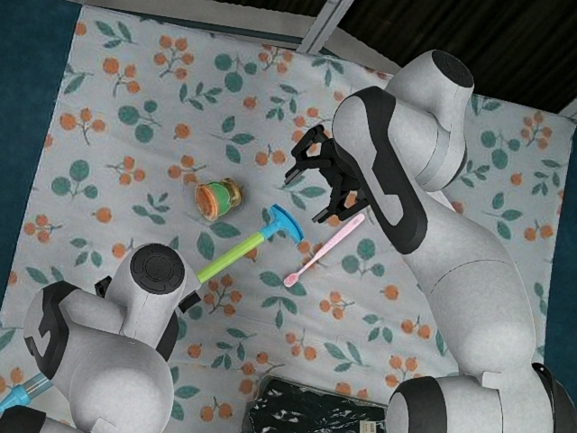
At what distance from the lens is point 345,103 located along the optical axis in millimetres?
1675

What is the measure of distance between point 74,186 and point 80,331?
0.652 m

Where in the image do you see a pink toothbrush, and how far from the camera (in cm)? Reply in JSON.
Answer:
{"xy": [338, 238], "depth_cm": 217.7}

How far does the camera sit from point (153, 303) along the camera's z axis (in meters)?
1.635

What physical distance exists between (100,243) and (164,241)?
101 mm

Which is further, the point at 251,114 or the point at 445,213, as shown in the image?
the point at 251,114

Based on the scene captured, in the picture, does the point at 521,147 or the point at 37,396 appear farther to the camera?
the point at 521,147

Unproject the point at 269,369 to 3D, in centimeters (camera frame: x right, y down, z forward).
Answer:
(-3.0, 23.9, 208.8)

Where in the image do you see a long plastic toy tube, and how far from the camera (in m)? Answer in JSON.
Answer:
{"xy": [279, 222], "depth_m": 2.071}

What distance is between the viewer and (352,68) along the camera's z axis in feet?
7.504

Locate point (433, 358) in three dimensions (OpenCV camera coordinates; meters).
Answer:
(0.235, 0.230, 2.164)

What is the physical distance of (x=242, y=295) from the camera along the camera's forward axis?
6.934 feet

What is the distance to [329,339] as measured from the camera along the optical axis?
6.983 ft

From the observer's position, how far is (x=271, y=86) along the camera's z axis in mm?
2240

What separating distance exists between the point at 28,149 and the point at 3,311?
0.265m

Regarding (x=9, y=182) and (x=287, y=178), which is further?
(x=9, y=182)

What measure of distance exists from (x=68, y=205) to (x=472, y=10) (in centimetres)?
94.8

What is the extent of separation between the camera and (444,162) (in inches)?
66.58

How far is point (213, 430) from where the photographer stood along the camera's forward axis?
80.13 inches
